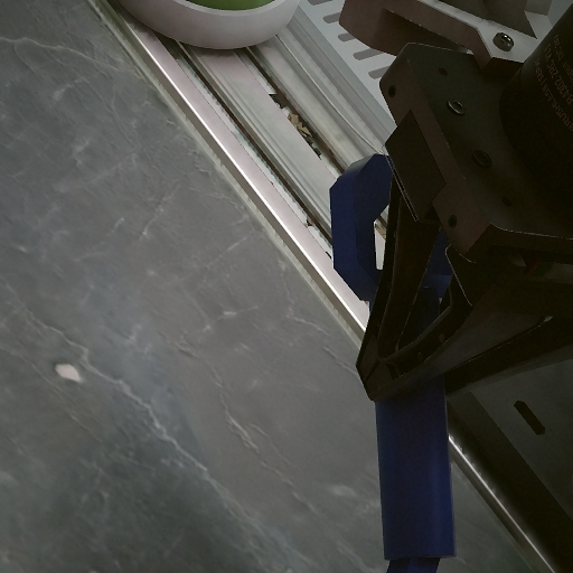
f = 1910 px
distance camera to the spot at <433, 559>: 0.546 meters
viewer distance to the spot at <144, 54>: 0.760 meters
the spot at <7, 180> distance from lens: 0.686 meters
